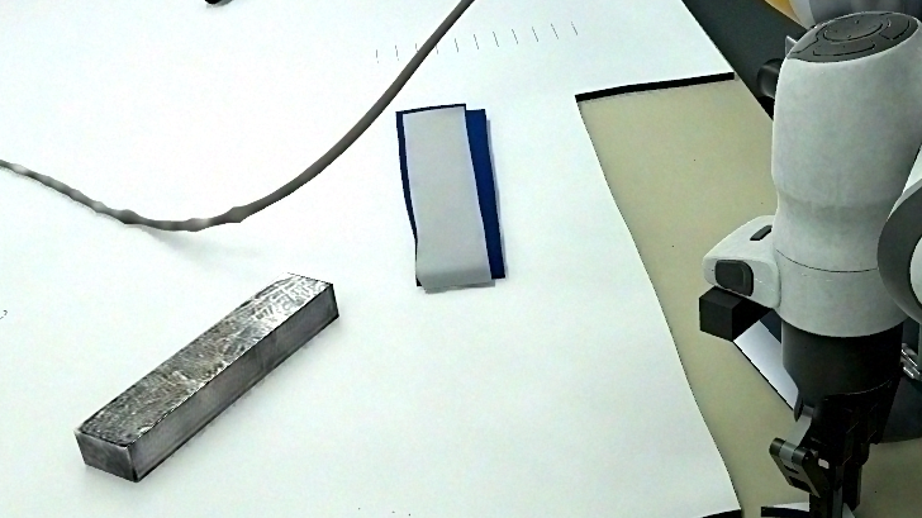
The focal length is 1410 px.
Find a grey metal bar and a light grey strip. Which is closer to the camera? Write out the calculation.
Grey metal bar: at (219, 381), depth ~ 114.9 cm
Light grey strip: at (452, 202), depth ~ 140.4 cm
Comparison: 114.9 < 140.4
Closer: grey metal bar
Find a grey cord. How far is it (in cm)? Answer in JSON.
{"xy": [333, 153], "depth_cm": 125.7}
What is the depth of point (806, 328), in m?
0.853
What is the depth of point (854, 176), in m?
0.783
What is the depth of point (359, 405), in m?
1.151
